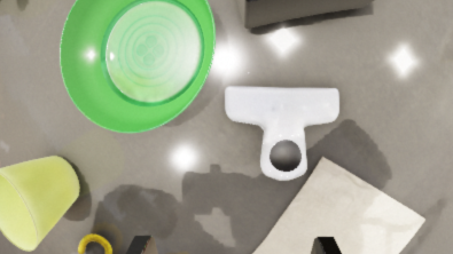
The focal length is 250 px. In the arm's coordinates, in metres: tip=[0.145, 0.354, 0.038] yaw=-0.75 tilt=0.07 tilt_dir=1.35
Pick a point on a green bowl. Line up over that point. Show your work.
Green bowl: pixel (127, 47)
Spot straight below the gripper: (239, 157)
Offset right in the image ~ -0.095 m
Offset up in the image ~ 0.095 m
Image right, in the arm's axes = (cos(yaw), sin(yaw)) = (cos(-0.75), sin(-0.75)) = (0.732, -0.682)
Image up, in the arm's axes = (-sin(yaw), cos(yaw)) = (0.682, 0.732)
Move = offset right * image right + offset up * image up = -0.095 * (0.732, -0.682) + 0.095 * (0.682, 0.732) = (-0.005, 0.134) m
Target = tip + move = (0.145, 0.354) + (-0.005, 0.134) = (0.140, 0.488) m
Distance to move = sqrt((-0.005)**2 + 0.134**2) = 0.134 m
Already lined up (within 0.02 m)? 0.134 >= 0.02, so no
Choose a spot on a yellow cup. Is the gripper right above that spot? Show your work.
Yellow cup: pixel (13, 192)
Spot straight below the gripper: (239, 157)
Offset right in the image ~ -0.227 m
Offset up in the image ~ -0.035 m
Image right, in the arm's axes = (cos(yaw), sin(yaw)) = (cos(-0.75), sin(-0.75)) = (0.732, -0.682)
Image up, in the arm's axes = (-sin(yaw), cos(yaw)) = (0.682, 0.732)
Move = offset right * image right + offset up * image up = -0.227 * (0.732, -0.682) + (-0.035) * (0.682, 0.732) = (-0.190, 0.129) m
Target = tip + move = (0.145, 0.354) + (-0.190, 0.129) = (-0.045, 0.483) m
Distance to move = sqrt((-0.190)**2 + 0.129**2) = 0.230 m
Lined up (within 0.02 m)? 0.230 >= 0.02, so no
